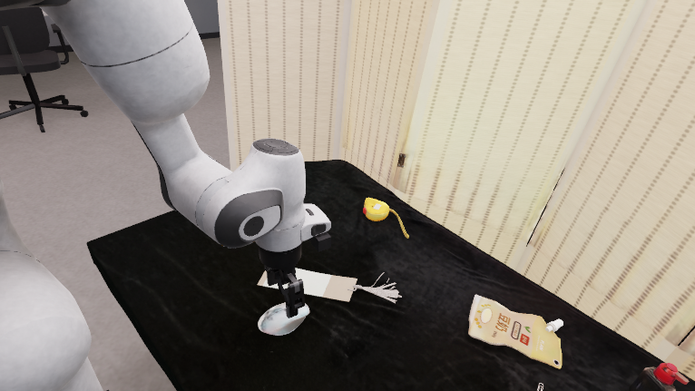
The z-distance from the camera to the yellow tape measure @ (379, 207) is one hundred twelve centimetres.
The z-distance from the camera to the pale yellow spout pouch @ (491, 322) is eighty-one centimetres.
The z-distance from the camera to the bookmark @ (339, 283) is ninety centimetres.
